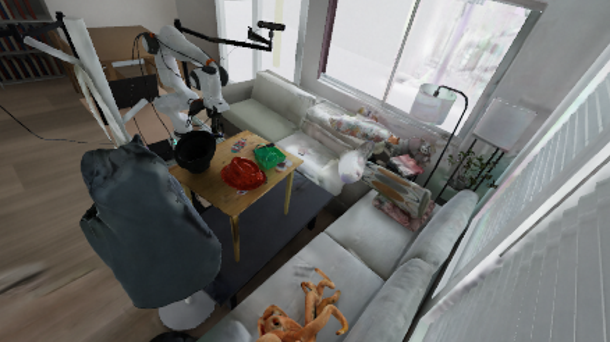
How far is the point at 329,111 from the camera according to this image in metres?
2.775

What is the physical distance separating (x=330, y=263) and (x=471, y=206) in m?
1.087

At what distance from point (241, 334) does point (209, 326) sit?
52.7 cm

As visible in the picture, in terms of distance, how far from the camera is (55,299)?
175.7cm

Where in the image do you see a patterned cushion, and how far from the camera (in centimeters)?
(386, 186), 201.6 centimeters

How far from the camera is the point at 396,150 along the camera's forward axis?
2495 mm

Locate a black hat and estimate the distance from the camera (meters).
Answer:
[195,145], 1.526 meters

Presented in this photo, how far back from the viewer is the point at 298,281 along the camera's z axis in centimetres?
157.9

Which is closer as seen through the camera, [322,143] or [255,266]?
[255,266]

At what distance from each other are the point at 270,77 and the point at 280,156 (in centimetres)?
185.2

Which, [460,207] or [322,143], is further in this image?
[322,143]

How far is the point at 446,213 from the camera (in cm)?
174.3

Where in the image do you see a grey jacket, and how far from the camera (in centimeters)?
(145, 202), 89.4 centimeters

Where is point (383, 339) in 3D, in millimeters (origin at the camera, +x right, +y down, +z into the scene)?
(333, 711, 1056)

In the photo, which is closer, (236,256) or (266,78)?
(236,256)

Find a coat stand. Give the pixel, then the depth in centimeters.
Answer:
[103,89], 76.3 centimeters

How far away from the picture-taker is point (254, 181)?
55.17 inches

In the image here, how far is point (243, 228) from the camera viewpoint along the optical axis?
6.007 ft

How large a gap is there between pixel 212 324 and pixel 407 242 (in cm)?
147.8

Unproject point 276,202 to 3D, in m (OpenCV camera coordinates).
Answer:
(-0.219, 0.249, 2.056)

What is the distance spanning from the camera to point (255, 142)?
1741 mm
